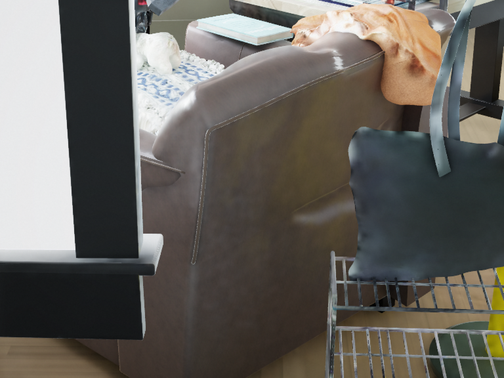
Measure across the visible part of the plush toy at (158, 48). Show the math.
Real size ≈ 10.1 cm
Edge pixels: (158, 32), (158, 72)
Size in pixels = 72 - 32 = 40 px
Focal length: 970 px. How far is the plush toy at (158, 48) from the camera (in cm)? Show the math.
Distance = focal length × real size / size in pixels = 970 × 10.1 / 40 = 244.9 cm
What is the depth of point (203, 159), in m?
1.837
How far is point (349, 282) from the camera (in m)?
2.047
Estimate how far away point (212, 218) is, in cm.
193.4
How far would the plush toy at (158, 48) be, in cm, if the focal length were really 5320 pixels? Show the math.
Distance = focal length × real size / size in pixels = 5320 × 10.1 / 40 = 1343.3 cm
